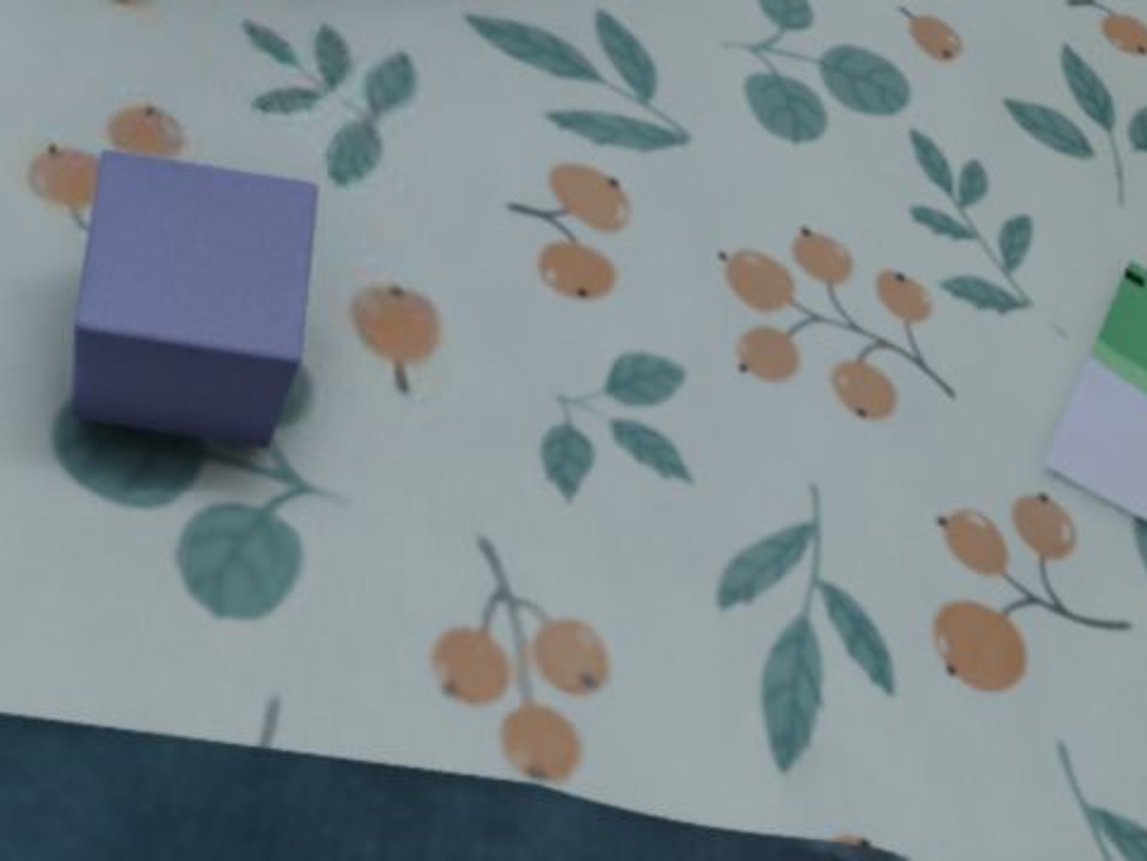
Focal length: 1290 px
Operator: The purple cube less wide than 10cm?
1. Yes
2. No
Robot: 1.
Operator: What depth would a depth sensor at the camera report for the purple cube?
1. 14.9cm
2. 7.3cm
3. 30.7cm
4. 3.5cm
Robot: 3.
